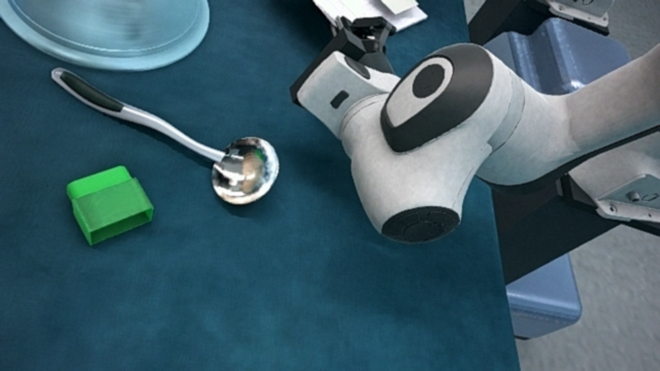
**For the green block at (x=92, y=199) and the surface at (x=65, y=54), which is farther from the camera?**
the surface at (x=65, y=54)

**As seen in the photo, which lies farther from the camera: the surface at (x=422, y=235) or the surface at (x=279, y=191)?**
the surface at (x=279, y=191)

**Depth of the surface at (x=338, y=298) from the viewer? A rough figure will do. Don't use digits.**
fifty-three centimetres

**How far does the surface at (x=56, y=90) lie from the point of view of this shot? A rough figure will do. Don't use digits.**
fifty-three centimetres

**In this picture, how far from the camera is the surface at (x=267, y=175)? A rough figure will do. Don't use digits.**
fifty-five centimetres

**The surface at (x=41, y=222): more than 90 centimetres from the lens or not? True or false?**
false

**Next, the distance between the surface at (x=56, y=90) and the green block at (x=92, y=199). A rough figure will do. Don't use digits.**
sixteen centimetres

